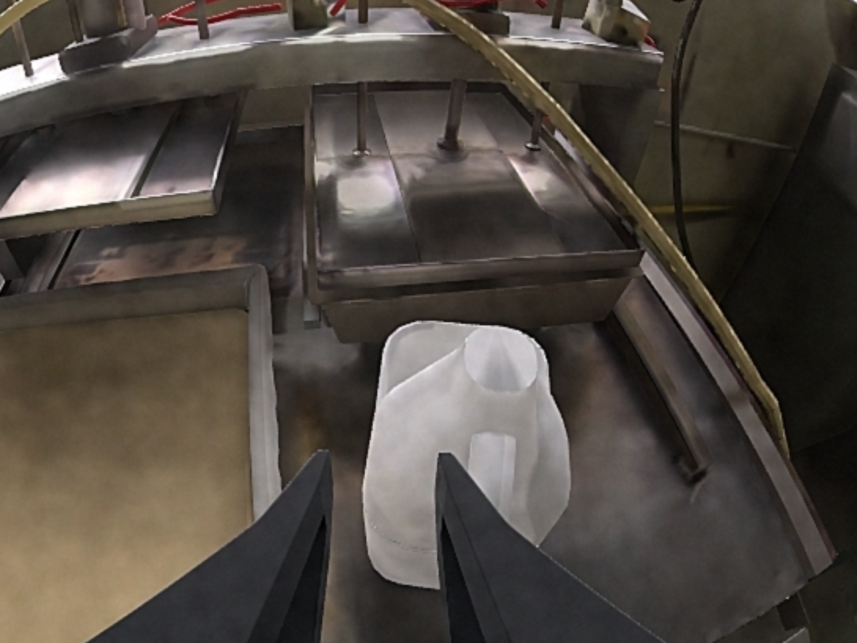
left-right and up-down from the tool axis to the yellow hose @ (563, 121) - 18 cm to the right, 5 cm up
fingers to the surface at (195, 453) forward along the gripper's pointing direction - 18 cm
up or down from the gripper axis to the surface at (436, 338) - down
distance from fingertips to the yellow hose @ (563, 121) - 44 cm
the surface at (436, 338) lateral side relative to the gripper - right
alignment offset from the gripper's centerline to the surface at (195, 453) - 15 cm to the left, 18 cm down
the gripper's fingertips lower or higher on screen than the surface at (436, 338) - lower
